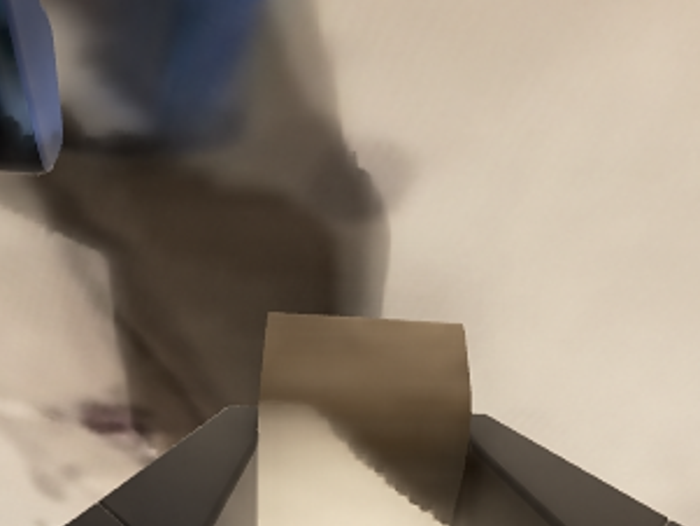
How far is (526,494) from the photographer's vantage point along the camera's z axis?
8.2 cm

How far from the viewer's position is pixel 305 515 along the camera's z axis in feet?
0.348

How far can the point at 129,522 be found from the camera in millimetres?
71

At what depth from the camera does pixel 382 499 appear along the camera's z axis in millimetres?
104

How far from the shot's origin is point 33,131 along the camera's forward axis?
0.089 meters

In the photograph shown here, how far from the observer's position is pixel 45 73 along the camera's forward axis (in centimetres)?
9.1
